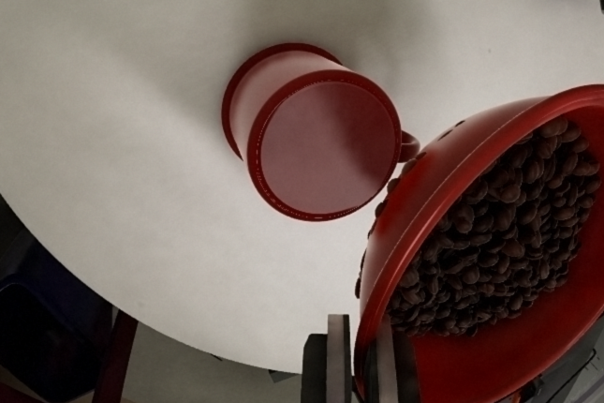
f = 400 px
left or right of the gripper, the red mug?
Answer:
Left.
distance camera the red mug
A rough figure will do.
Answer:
18 cm.
